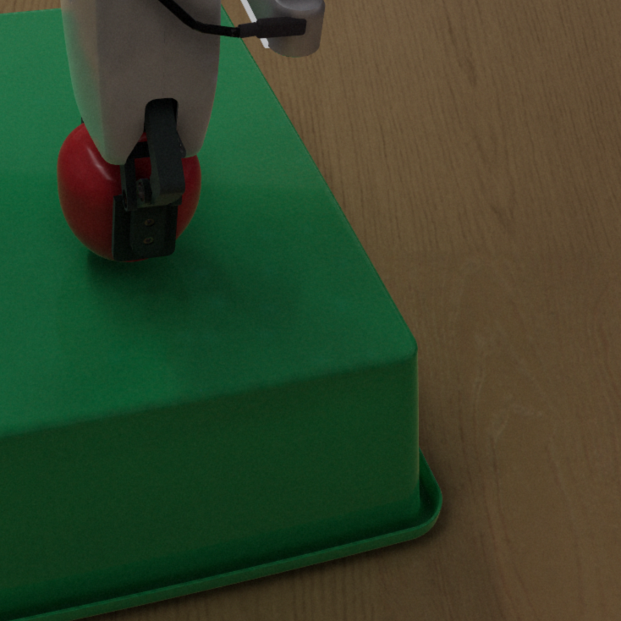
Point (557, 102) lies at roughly 47.4 in from the camera.
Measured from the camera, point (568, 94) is 47.8 in away.
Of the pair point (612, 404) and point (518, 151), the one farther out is point (518, 151).
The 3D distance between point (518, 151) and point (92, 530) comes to 20.2 in.
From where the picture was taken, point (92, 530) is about 30.7 in away.
